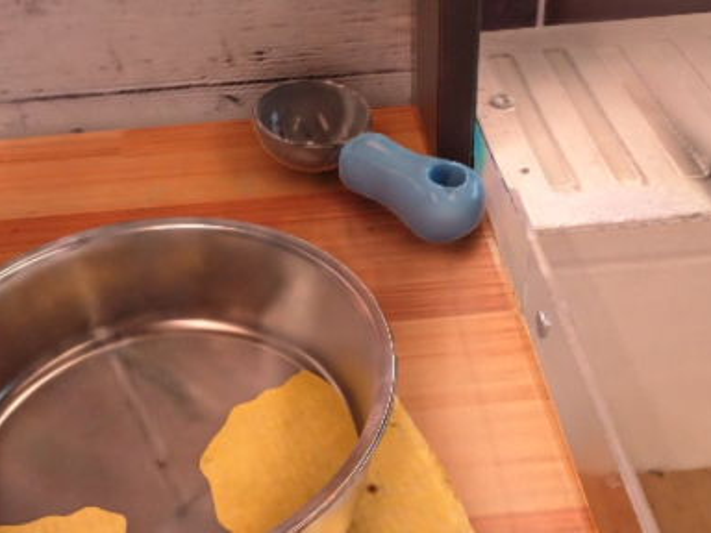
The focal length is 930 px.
- the spot at pixel <337, 180> camera depth: 281 millimeters.
- distance from the spot at pixel <334, 71> to the silver metal pan at <136, 317>: 122 millimeters.
- distance camera to the silver metal pan at <136, 317>: 221 millimeters.
- proximity winner the spot at pixel <86, 371> vs the spot at pixel <334, 71>: The spot at pixel <86, 371>.
